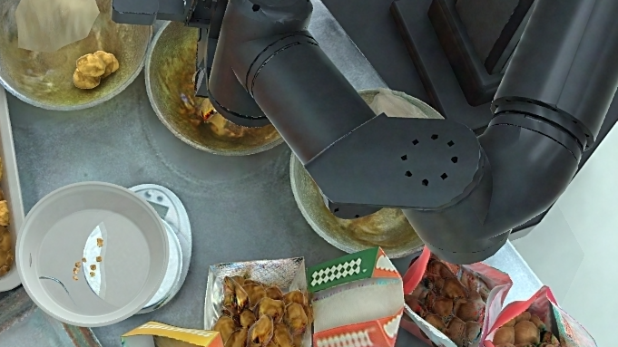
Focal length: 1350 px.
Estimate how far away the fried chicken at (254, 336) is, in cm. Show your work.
Physical size ≈ 9.8 cm
Edge pixels: (212, 327), (301, 346)
Apparent size = √((301 − 212)² + (346 − 327)²) = 91 px
Depth = focal length × physical size ÷ apparent size = 1350 × 9.8 ÷ 91 = 145.4 cm
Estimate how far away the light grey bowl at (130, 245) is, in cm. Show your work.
Physical size ≈ 16.8 cm
Edge pixels: (15, 254), (169, 254)
Apparent size = 169 − 15 = 154 px
Depth = focal length × physical size ÷ apparent size = 1350 × 16.8 ÷ 154 = 147.3 cm
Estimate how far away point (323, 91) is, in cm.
113.8
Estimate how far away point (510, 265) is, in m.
1.53
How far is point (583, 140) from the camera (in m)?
1.05
